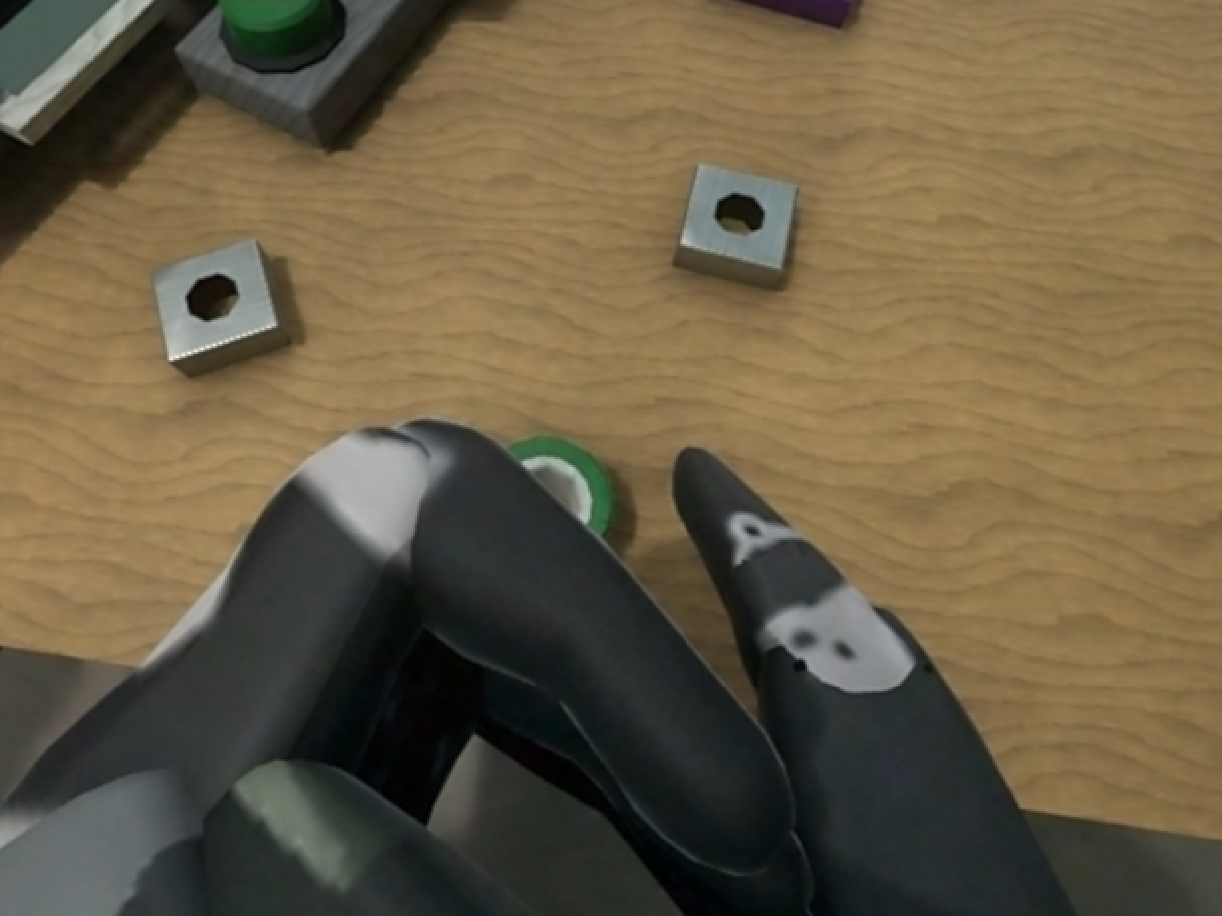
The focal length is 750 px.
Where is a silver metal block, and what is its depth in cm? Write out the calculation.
Location: (722, 251)
Edges: (683, 213), (788, 239)
Apparent span = √((788 - 683)² + (239 - 213)²) = 108 px
True span ≈ 2.8 cm
Distance from the camera = focal length · true span / apparent span = 750 · 2.8 / 108 = 19.4 cm
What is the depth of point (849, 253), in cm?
20.8
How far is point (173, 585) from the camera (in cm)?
17.4
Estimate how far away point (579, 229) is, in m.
0.211
